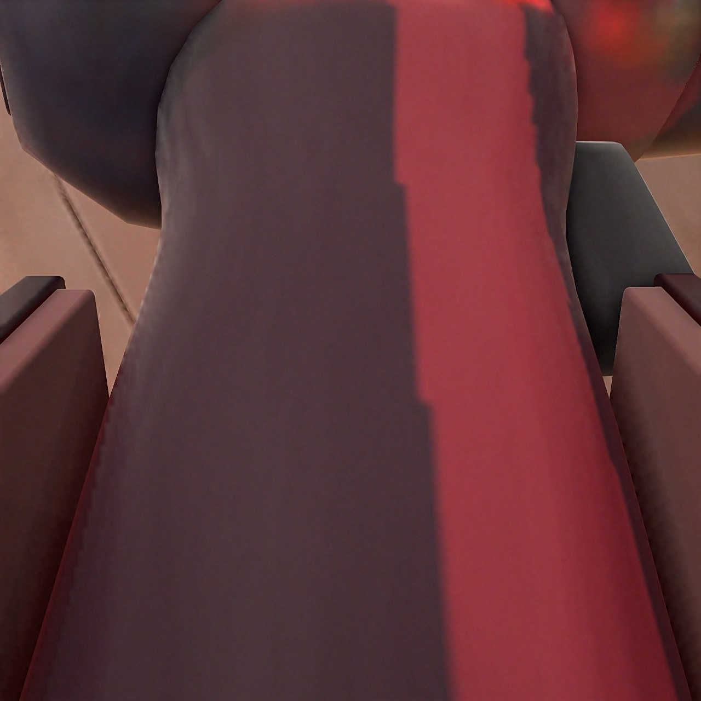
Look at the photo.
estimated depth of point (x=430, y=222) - 69 mm
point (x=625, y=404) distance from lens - 72 mm
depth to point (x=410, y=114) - 77 mm
